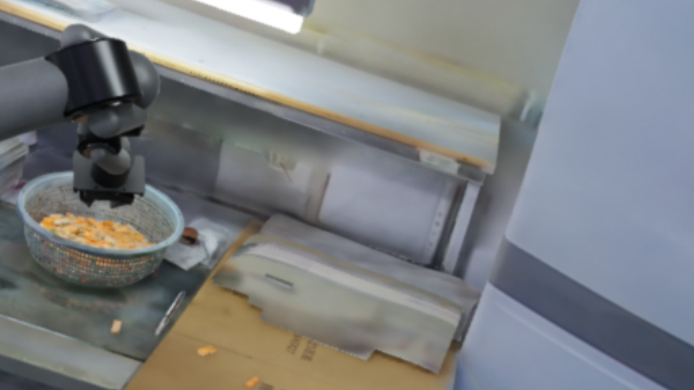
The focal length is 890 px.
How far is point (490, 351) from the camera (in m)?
1.501
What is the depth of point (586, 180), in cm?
132.7
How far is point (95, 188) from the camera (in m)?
1.296
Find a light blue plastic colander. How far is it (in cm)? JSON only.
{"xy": [160, 199], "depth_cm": 158.3}
